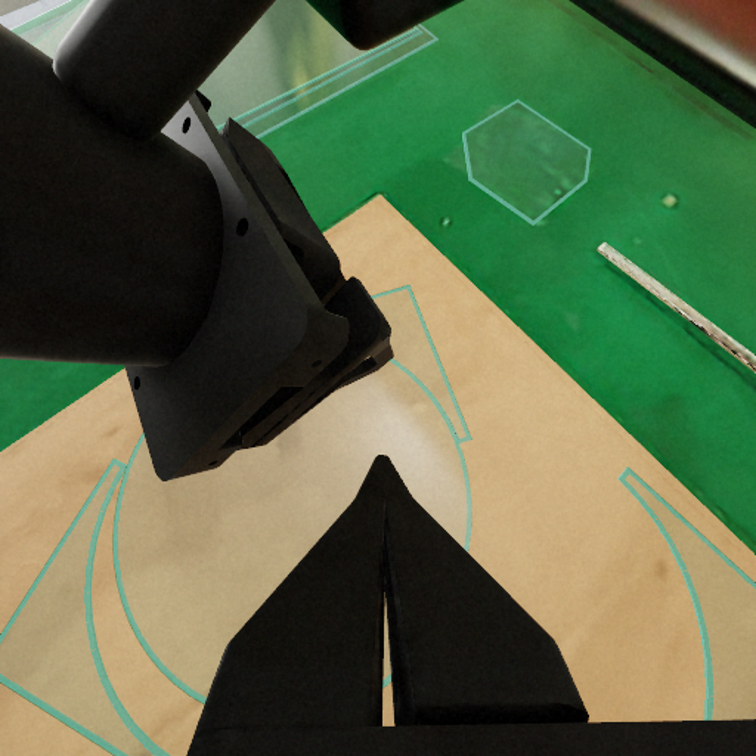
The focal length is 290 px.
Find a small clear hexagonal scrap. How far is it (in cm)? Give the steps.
Pixel: (510, 161)
Opposite edges: (474, 125), (571, 193)
Apparent span = √((571 - 474)² + (193 - 125)²) = 118 px
Physical span ≈ 9.1 cm
Distance = focal length · physical span / apparent span = 290 · 9.1 / 118 = 22.4 cm
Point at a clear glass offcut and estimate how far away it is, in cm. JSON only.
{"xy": [90, 706], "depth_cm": 12.7}
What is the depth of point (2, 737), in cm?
12.6
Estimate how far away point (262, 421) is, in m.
0.086
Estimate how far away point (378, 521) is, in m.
0.064
